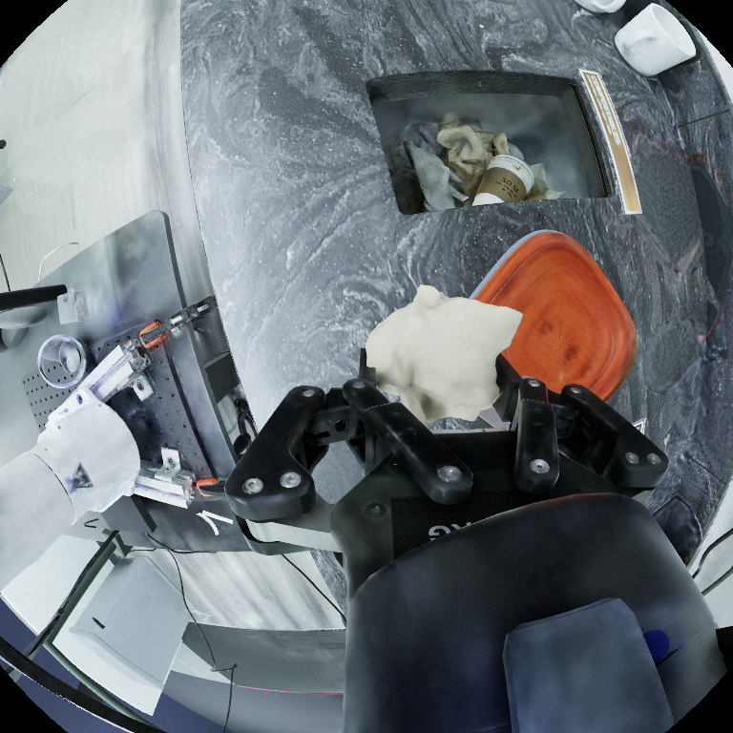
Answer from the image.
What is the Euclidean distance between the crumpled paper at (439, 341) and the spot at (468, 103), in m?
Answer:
Around 0.477 m
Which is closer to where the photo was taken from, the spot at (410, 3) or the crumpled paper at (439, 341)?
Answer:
The crumpled paper at (439, 341)
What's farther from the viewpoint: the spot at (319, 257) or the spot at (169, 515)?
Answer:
The spot at (169, 515)
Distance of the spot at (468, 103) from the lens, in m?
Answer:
Around 0.373 m
